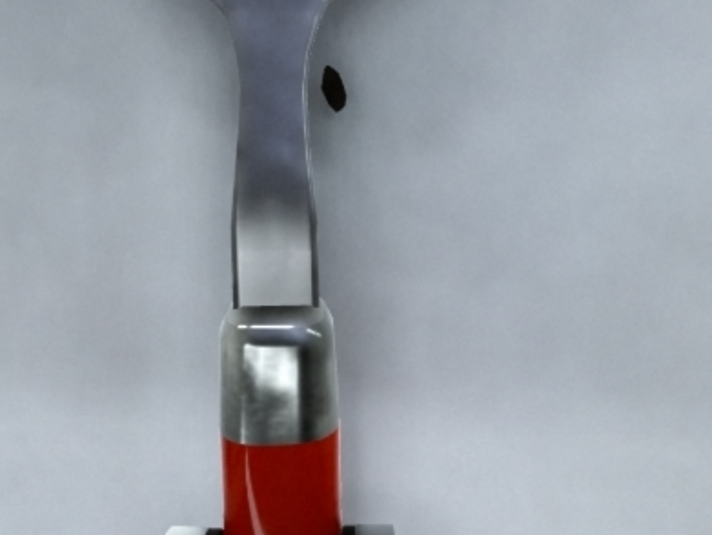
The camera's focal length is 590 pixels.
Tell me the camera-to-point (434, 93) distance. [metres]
0.089
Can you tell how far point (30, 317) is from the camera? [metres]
0.103
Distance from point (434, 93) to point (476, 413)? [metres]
0.060
